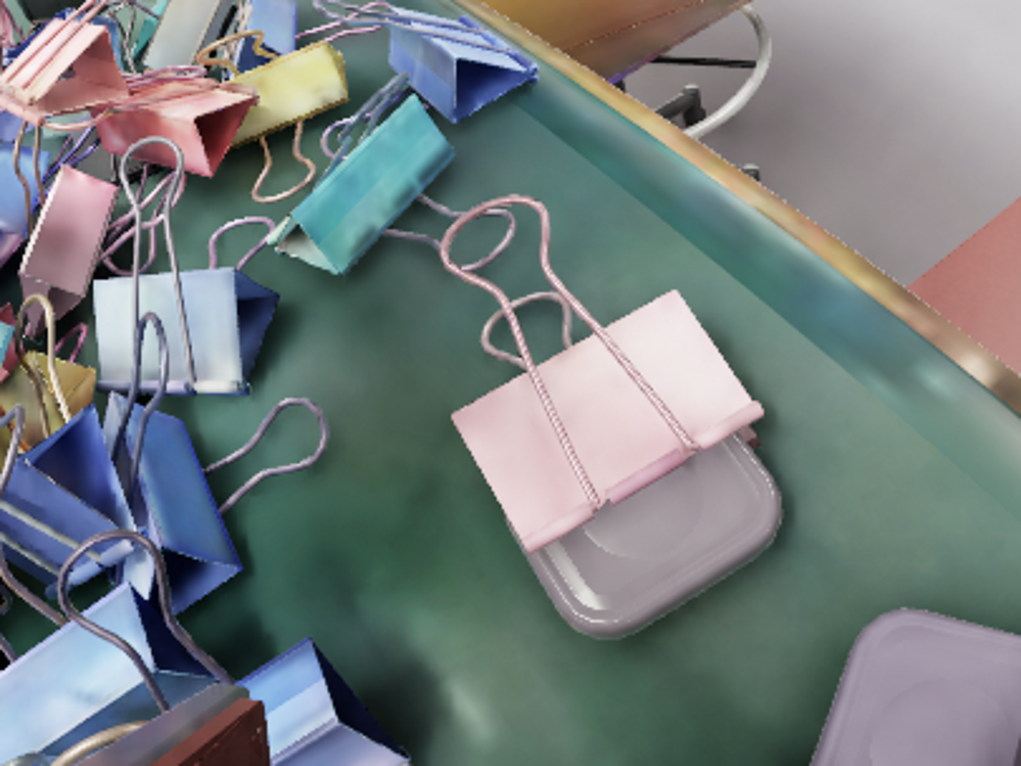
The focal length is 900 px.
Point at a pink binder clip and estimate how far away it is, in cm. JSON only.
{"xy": [576, 422], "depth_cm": 17.2}
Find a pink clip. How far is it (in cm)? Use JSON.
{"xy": [71, 195], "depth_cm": 25.3}
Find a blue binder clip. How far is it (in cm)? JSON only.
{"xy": [301, 699], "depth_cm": 13.5}
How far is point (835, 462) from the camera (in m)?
0.18
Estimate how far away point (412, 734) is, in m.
0.16
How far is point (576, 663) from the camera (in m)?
0.16
